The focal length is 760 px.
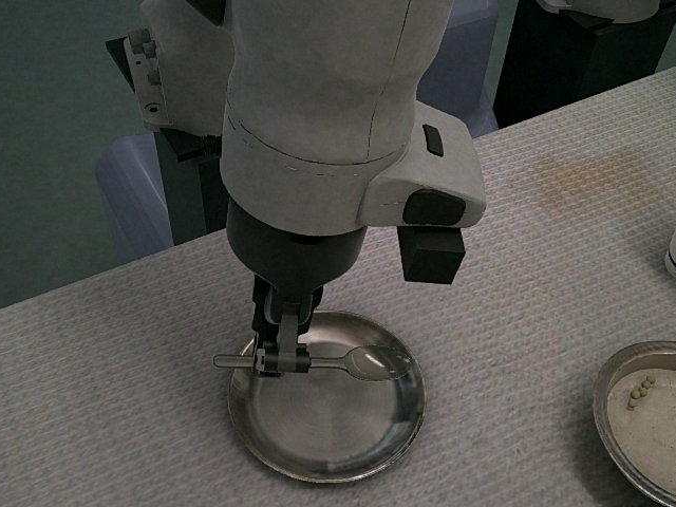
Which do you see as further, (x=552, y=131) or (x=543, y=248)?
(x=552, y=131)

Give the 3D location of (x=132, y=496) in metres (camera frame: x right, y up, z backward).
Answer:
(-0.132, -0.156, -0.490)

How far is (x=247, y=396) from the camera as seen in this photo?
53.7 centimetres

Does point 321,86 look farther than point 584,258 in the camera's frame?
No

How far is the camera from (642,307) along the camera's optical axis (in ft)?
2.00

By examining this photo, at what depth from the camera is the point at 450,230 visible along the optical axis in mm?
378

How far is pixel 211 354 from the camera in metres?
0.56

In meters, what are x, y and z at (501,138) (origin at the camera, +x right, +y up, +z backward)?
(0.161, 0.113, -0.743)

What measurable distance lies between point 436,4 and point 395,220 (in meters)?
0.11

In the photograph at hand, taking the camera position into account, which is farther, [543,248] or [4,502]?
[543,248]

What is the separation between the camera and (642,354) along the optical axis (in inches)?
20.99

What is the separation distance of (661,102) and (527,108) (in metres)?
0.26

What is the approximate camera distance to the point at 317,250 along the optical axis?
1.228 feet

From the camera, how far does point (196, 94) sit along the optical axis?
68.9 cm

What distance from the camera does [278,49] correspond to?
28.9cm

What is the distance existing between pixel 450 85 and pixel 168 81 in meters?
0.37

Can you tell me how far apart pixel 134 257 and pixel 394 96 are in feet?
3.01
